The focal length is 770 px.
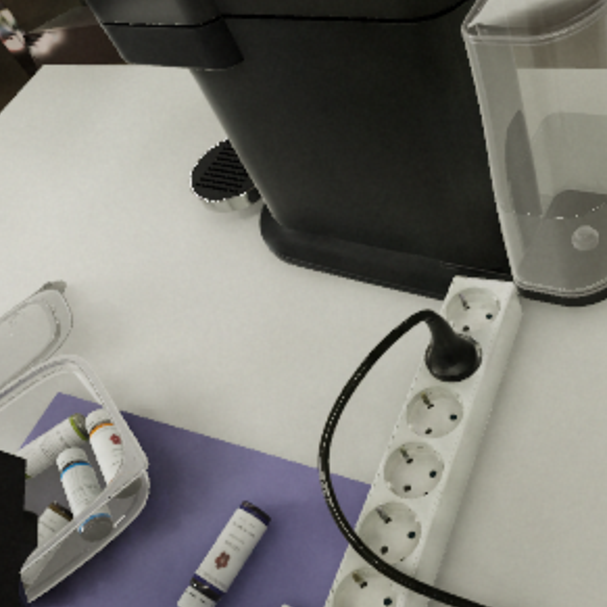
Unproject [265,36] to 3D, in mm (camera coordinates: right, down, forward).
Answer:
(-23, -171, 504)

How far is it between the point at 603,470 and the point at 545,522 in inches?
1.97

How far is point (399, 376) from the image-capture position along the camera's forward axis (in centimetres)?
57.3

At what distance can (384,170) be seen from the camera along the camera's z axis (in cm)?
55.1

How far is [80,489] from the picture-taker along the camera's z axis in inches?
23.10

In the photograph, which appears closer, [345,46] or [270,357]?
[345,46]

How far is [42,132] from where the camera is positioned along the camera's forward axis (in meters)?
0.991

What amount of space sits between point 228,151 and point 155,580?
1.328 feet

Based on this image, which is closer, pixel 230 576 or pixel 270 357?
pixel 230 576

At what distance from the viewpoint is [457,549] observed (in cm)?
47.7

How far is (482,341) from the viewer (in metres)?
0.516

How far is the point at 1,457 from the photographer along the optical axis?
1.176ft

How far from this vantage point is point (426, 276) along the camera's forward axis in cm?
61.1

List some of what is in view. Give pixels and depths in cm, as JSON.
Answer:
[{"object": "clear water tank", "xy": [553, 107], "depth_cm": 41.5}, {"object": "white power strip", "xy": [424, 493], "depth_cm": 48.4}, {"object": "black power cable", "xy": [416, 587], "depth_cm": 42.3}]

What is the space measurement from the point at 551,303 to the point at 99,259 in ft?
1.486

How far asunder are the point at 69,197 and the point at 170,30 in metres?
0.394

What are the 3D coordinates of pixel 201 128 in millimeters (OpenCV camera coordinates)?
(-111, -193, 871)

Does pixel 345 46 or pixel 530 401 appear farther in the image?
pixel 530 401
